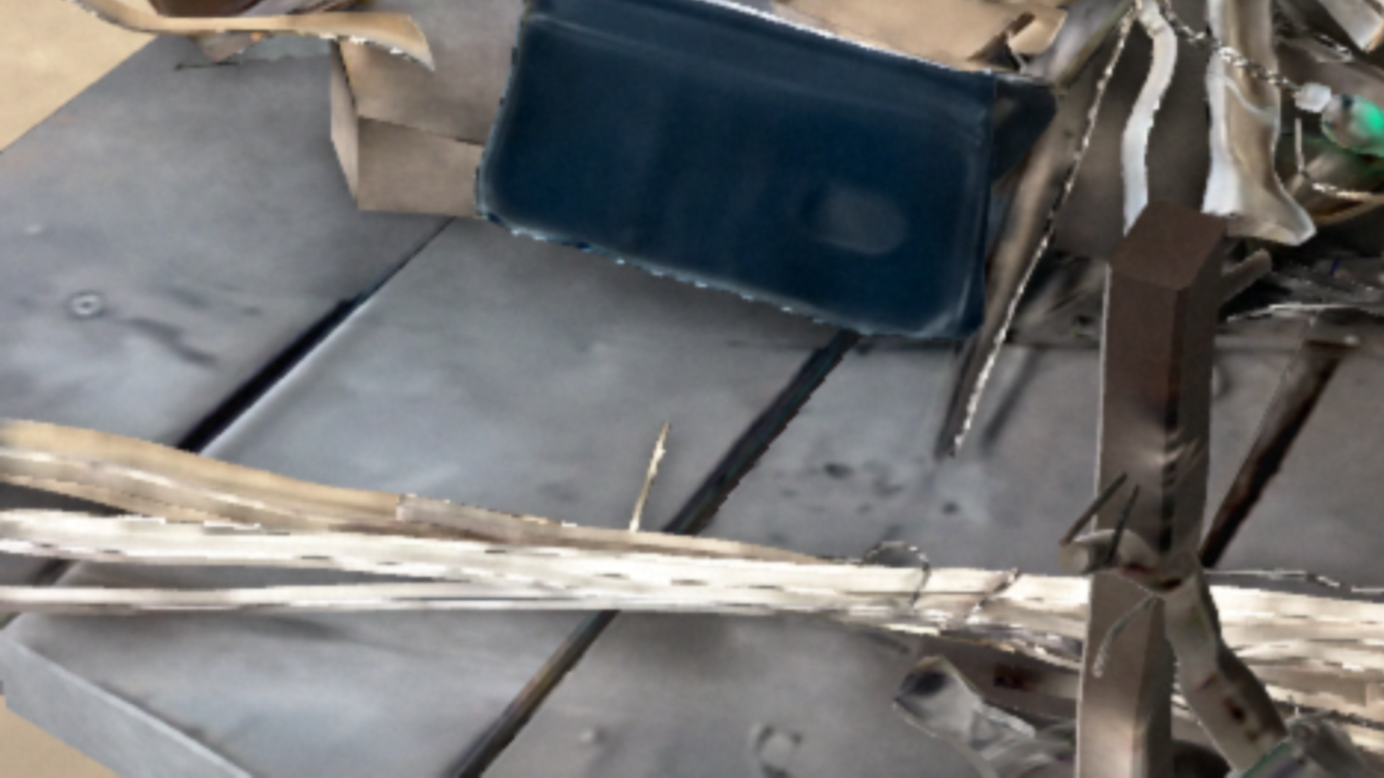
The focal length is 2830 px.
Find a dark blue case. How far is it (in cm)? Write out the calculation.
Pixel: (646, 116)
Opposite edges: (509, 69), (990, 210)
Size in the image = sqrt((990 - 509)**2 + (210 - 69)**2) = 501 px
Actual size ~ 18.2 cm
Depth = focal length * actual size / size in the image = 2830 * 18.2 / 501 = 102.8 cm
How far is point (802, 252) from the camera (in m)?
1.014
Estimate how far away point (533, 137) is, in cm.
100.1
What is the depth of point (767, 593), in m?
0.866
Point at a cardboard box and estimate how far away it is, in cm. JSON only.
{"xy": [445, 31], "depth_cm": 105.9}
